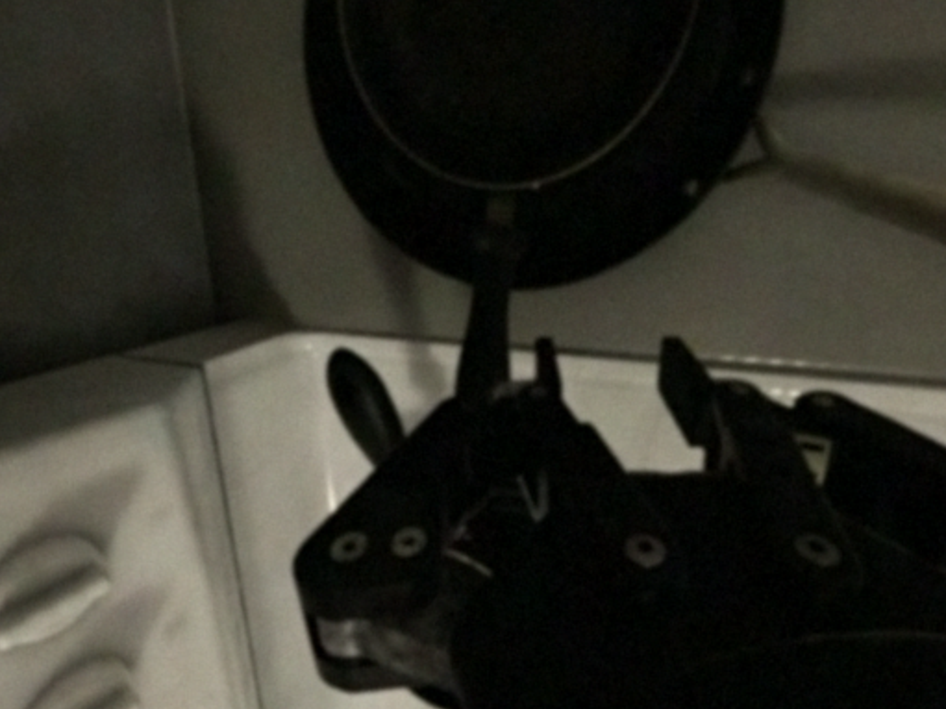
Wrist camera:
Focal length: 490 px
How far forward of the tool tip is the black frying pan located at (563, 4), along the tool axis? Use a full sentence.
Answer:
Along the tool axis, the black frying pan located at (563, 4) sits beyond the tool tip by 16.3 cm.
